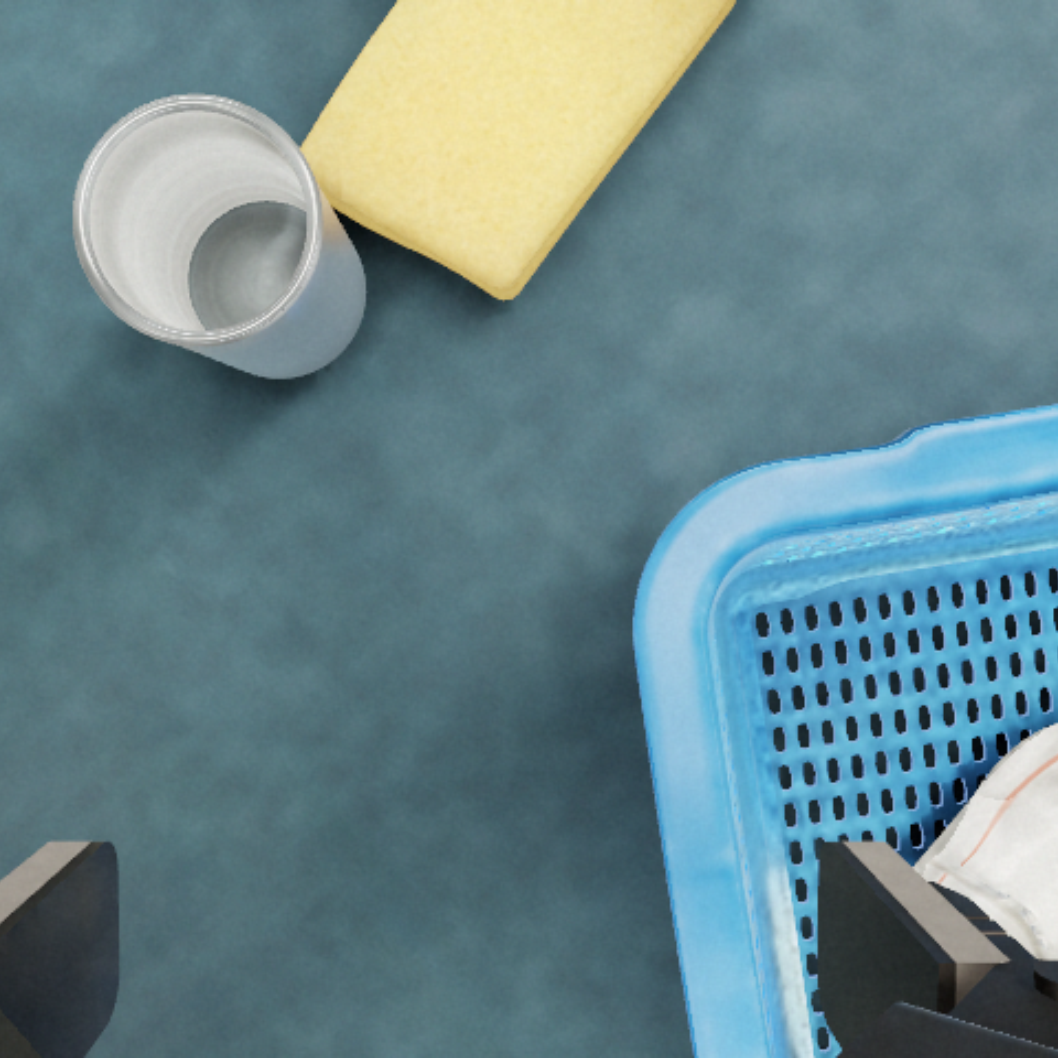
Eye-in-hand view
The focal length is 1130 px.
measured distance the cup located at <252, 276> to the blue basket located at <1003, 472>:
207mm
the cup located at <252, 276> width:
53mm
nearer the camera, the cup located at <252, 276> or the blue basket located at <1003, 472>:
the blue basket
